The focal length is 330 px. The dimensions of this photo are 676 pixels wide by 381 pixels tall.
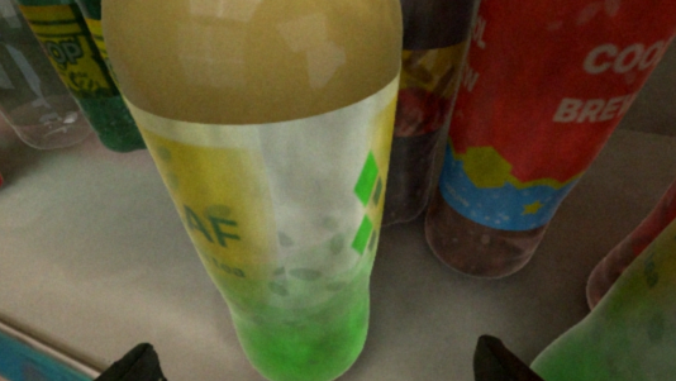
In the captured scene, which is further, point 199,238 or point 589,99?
point 589,99

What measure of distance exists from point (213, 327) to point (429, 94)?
169 mm

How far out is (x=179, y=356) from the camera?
16.4 cm

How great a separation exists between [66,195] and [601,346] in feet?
1.134

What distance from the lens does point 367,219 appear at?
0.089m

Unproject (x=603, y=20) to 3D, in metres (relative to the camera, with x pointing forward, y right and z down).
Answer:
(0.104, 0.080, -0.051)

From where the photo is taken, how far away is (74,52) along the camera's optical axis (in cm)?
23.9

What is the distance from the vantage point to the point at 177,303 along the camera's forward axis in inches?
7.38

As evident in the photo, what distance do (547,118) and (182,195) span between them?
0.128 m

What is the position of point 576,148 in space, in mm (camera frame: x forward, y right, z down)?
(133, 94, -16)

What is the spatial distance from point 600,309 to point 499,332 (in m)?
0.078

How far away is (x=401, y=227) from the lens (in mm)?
234

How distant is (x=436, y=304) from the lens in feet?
0.617

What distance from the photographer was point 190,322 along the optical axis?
0.179 meters

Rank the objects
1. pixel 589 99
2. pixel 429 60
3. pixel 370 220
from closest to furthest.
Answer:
pixel 370 220
pixel 589 99
pixel 429 60

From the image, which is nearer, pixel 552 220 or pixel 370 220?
pixel 370 220

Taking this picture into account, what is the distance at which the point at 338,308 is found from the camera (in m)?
0.109
